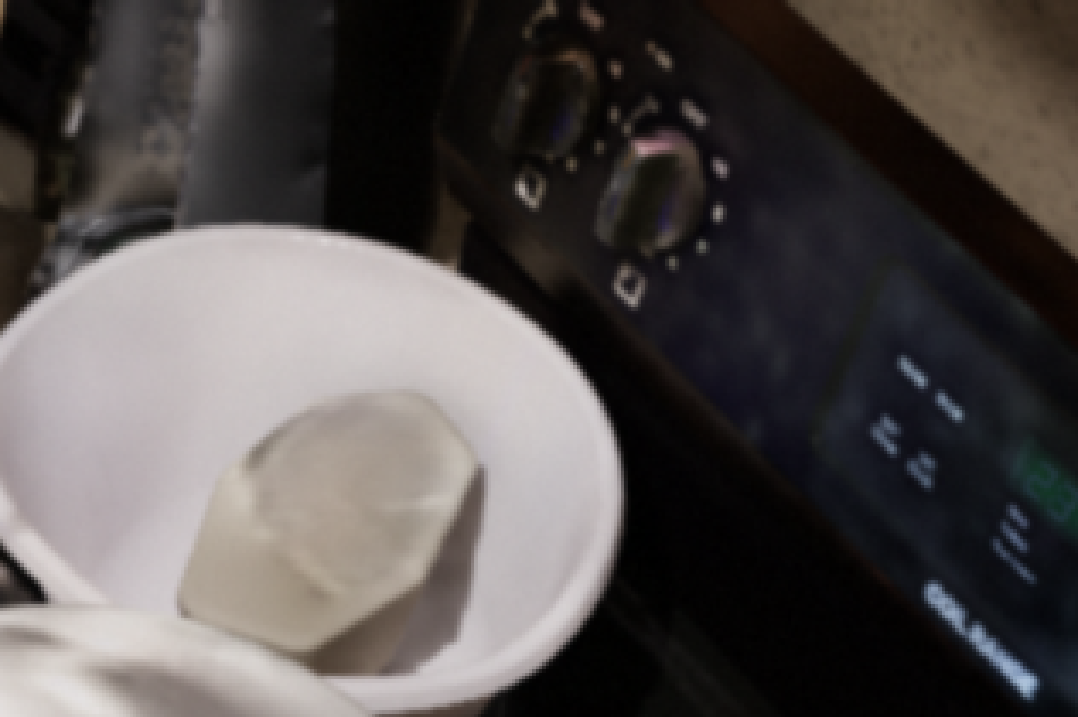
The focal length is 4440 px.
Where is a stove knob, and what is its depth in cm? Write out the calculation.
Location: (571, 93)
Opposite edges: (547, 34), (547, 153)
Size in the image = 153 − 34 = 119 px
True size ≈ 5.1 cm
Distance from the camera = focal length × true size / size in the image = 4440 × 5.1 / 119 = 190.3 cm
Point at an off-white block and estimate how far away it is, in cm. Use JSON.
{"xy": [315, 585], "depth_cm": 182.0}
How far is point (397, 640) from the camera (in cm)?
186.1
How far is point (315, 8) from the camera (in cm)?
197.7
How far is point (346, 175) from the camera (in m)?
2.052
